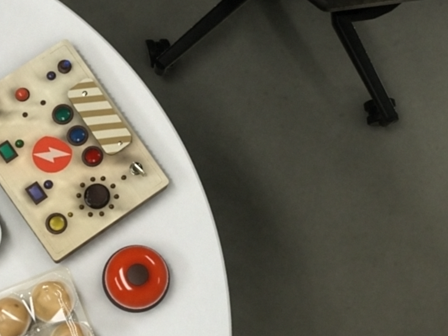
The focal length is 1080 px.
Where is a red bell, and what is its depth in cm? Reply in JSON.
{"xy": [148, 282], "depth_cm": 110.8}
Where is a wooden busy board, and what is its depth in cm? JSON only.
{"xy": [70, 165], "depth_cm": 113.5}
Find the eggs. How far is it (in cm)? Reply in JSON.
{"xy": [15, 317], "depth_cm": 105.4}
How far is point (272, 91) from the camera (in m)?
1.97
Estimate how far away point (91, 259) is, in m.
1.15
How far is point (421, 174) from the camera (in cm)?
197.2
